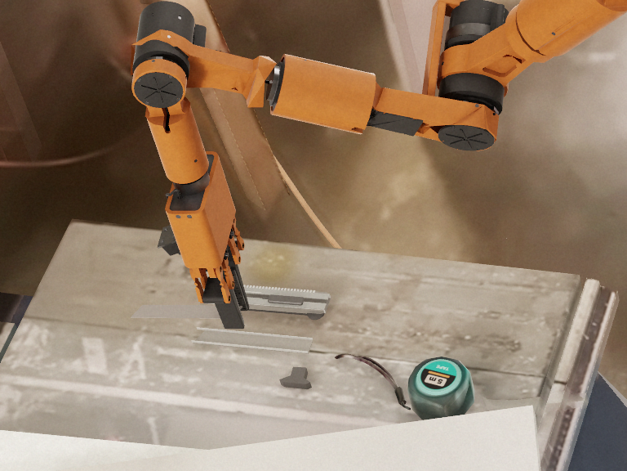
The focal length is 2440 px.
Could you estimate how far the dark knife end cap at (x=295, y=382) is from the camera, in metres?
2.59 metres

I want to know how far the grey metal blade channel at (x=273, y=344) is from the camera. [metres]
2.64 metres

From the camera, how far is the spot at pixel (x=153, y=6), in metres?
2.34 metres

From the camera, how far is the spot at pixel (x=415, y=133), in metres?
2.38 metres

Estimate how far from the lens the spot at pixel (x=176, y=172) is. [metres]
2.36 metres

